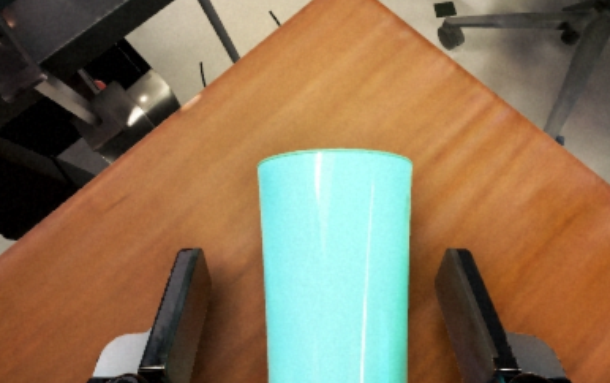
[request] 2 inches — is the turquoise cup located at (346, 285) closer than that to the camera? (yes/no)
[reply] No
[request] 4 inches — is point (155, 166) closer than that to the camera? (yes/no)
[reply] No
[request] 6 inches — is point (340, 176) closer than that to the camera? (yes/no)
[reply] Yes
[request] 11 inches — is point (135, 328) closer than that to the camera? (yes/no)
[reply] Yes
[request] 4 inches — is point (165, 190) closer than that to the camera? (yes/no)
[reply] No
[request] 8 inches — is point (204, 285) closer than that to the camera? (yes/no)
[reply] Yes
